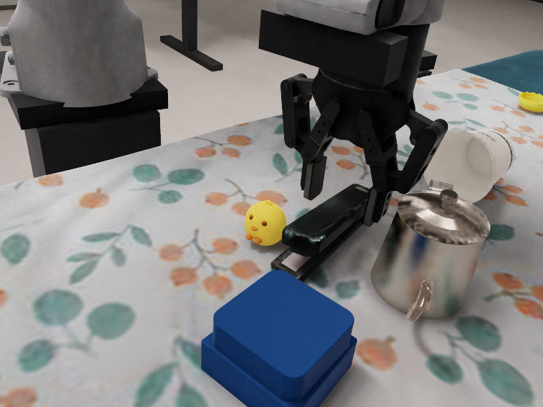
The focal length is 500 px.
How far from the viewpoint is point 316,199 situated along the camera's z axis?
1.596ft

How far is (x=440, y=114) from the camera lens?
0.70m

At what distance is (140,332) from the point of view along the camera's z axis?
0.34 metres

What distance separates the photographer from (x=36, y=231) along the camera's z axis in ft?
1.36

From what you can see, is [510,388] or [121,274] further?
[121,274]

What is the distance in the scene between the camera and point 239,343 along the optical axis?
0.918 ft

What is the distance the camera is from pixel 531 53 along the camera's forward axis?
102.7 cm

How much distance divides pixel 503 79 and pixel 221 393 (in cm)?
78.5

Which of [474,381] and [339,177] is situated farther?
[339,177]

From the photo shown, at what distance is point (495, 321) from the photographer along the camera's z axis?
0.37 meters

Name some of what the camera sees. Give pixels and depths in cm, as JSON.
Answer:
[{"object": "pitcher lid", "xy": [447, 209], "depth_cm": 34.5}, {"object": "silver metal pitcher", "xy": [433, 278], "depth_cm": 34.3}, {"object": "black stapler", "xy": [325, 220], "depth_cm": 39.2}, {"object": "blue square block", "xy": [311, 349], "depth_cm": 27.8}, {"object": "yellow toy bird", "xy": [261, 215], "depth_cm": 40.5}]

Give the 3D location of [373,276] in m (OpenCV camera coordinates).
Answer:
(0.079, 0.056, 0.389)

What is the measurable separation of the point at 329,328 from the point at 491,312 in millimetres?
157

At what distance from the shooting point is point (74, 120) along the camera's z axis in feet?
1.94

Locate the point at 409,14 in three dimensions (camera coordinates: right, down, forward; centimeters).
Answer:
(8.4, -11.6, 29.9)

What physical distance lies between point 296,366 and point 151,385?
3.72 inches

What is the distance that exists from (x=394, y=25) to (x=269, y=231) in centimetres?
18.6

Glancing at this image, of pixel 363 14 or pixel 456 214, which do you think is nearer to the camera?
pixel 363 14
